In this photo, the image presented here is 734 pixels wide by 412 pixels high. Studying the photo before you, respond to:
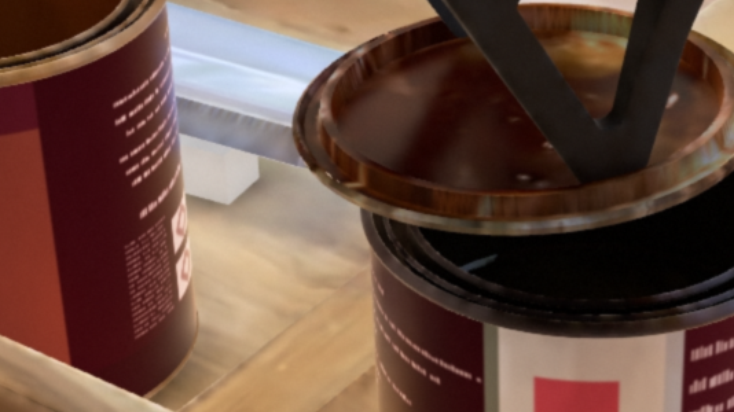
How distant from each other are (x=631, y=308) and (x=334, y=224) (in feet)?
0.881

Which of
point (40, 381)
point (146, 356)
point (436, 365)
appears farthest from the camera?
point (146, 356)

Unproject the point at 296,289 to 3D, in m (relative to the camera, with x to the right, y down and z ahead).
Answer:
(-0.023, 0.027, 0.724)

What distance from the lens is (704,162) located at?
0.485 meters

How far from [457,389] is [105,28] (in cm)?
17.3

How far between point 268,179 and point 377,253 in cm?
27.0

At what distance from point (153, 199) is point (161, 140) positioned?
0.017 metres

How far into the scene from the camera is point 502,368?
0.500m

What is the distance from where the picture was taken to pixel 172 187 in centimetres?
66.2

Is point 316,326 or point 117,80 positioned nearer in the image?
point 117,80

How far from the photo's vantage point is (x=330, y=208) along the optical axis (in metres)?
0.765

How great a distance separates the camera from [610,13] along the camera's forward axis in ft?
1.780

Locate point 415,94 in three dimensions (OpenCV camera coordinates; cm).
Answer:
(1.1, -2.6, 52.6)

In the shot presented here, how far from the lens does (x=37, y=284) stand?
2.080 ft

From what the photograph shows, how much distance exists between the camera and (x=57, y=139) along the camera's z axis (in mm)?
614

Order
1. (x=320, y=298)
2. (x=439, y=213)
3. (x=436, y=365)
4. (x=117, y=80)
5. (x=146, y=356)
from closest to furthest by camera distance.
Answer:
(x=439, y=213) → (x=436, y=365) → (x=117, y=80) → (x=146, y=356) → (x=320, y=298)

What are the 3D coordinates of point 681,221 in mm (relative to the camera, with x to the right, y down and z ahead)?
(82, 4, 589)

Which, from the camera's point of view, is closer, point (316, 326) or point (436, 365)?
point (436, 365)

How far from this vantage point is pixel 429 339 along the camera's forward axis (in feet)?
1.677

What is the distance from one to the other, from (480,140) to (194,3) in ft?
1.358

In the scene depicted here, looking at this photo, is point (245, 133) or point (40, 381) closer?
point (40, 381)

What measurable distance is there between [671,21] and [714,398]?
0.319 ft

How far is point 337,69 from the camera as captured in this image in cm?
52.8
